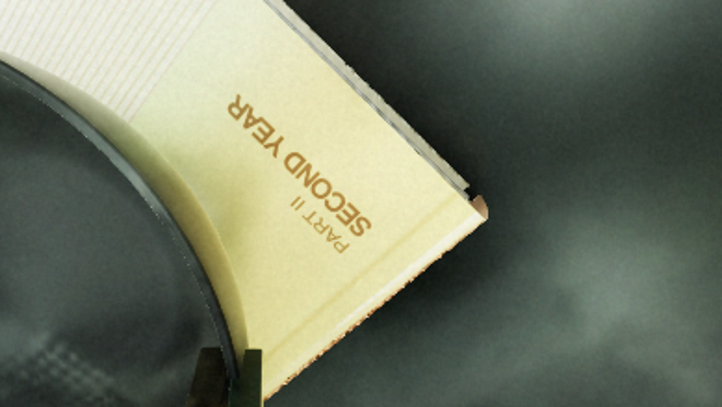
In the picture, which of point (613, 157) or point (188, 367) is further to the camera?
point (613, 157)

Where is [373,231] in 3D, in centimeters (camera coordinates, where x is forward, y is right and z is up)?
(16.2, 0.3, -0.9)

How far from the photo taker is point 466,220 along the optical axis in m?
0.158

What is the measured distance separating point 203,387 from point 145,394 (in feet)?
0.291

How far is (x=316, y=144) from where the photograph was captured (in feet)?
0.513

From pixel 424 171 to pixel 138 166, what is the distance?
86mm

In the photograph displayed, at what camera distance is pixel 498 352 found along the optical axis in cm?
21.5

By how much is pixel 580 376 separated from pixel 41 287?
20.7cm

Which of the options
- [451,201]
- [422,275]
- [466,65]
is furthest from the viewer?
[422,275]

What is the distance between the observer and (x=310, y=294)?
6.67 inches

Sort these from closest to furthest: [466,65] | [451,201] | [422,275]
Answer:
1. [451,201]
2. [466,65]
3. [422,275]

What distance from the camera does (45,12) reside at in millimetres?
153

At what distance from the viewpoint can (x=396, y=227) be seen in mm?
161

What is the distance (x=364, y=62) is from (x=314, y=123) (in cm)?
4.6

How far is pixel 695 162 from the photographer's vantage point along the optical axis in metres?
0.192

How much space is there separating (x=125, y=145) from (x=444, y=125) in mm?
123

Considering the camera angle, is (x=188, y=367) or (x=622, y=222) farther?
(x=622, y=222)

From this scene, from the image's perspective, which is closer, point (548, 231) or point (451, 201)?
point (451, 201)

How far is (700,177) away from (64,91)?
19.5cm

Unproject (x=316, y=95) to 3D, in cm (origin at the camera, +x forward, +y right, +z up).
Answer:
(15.3, -1.4, 3.1)

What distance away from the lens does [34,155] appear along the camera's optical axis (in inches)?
5.95

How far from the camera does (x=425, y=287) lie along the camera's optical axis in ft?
0.691

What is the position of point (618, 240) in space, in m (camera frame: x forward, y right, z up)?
(0.200, 0.089, -0.014)
